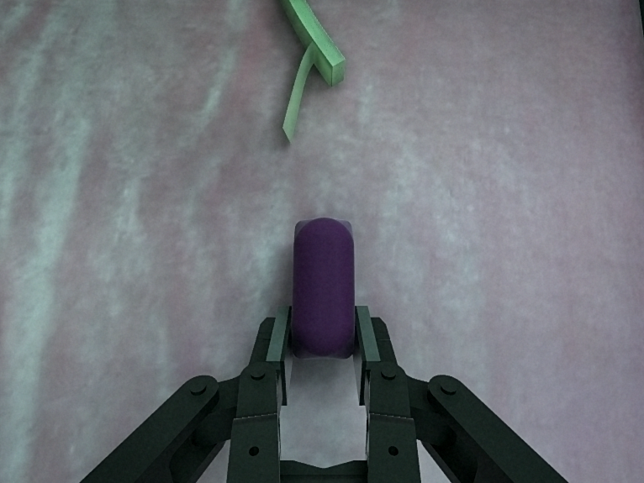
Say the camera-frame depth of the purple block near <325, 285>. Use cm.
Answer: 13.0
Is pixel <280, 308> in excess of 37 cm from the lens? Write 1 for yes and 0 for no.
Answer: 0
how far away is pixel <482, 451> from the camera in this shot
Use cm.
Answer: 9.0
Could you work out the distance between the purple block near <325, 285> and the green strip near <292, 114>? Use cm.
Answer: 11.0
